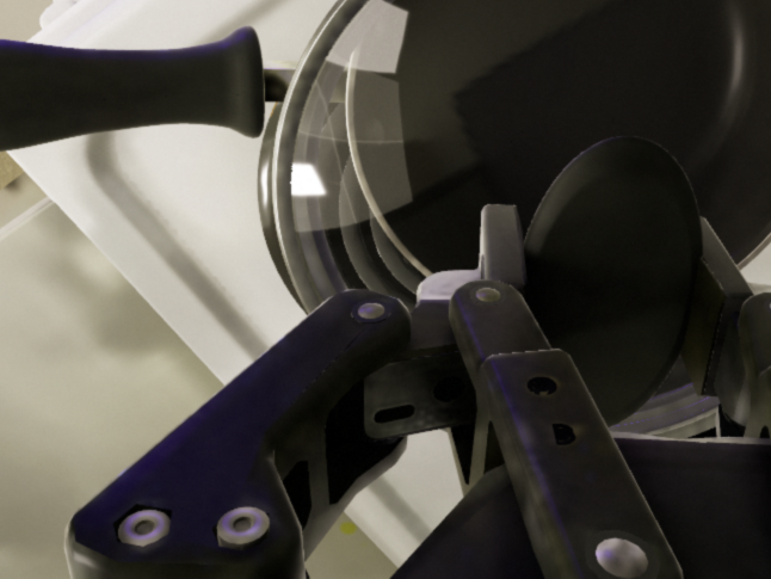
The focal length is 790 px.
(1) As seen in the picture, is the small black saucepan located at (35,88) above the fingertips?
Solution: yes
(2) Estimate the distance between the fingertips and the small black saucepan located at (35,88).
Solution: about 15.4cm
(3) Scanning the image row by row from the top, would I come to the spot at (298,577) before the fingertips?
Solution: no
